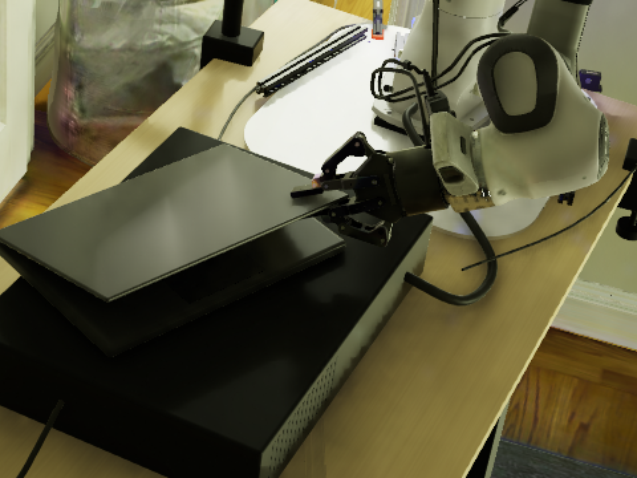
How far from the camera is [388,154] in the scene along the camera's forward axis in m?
1.773

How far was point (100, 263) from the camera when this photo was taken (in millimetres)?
1690

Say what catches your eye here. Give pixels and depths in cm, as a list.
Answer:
- laptop (147, 252): 170.7 cm

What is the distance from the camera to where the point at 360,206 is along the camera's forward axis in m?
1.786

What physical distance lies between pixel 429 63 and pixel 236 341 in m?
0.663

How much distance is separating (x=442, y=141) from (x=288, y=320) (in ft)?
0.855

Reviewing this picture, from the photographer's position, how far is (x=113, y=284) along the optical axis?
1.644m

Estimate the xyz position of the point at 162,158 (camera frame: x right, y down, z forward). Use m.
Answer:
(-0.194, -0.100, 1.968)

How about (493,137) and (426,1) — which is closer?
(493,137)

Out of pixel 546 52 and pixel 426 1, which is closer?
pixel 546 52

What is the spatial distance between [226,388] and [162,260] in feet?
0.510

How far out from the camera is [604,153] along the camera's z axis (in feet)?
5.575

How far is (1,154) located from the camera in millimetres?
3372

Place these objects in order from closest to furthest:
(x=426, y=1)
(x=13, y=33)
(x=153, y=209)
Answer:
(x=153, y=209) < (x=426, y=1) < (x=13, y=33)

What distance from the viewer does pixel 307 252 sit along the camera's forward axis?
1822mm

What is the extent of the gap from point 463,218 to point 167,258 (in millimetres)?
510

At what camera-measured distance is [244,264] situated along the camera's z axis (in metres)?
1.790

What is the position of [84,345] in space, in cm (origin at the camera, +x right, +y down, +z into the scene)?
(-24.8, 11.3, 167.2)
